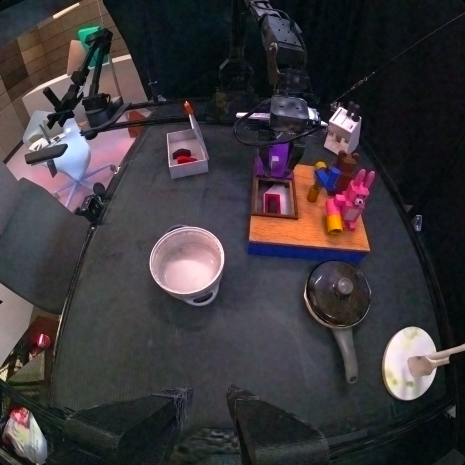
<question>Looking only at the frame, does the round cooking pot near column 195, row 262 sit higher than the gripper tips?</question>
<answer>Yes</answer>
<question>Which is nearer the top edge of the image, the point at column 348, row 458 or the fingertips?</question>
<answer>The fingertips</answer>
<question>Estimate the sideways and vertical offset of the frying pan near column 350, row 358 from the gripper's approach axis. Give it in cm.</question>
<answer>Right by 18.1 cm; down by 7.9 cm</answer>
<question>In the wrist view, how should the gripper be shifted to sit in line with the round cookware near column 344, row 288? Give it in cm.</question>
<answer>Right by 17.9 cm; up by 2.2 cm</answer>
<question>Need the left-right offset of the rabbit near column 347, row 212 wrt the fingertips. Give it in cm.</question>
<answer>Right by 21.0 cm</answer>
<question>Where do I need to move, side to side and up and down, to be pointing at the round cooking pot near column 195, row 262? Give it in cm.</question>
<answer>Left by 5.3 cm; up by 5.9 cm</answer>
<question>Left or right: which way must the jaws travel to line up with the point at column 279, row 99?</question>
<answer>Right</answer>
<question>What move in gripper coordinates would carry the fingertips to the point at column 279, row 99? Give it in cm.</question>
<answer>Right by 7.2 cm; up by 27.1 cm; forward by 12.4 cm</answer>
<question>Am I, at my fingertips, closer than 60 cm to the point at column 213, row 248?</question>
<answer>Yes</answer>
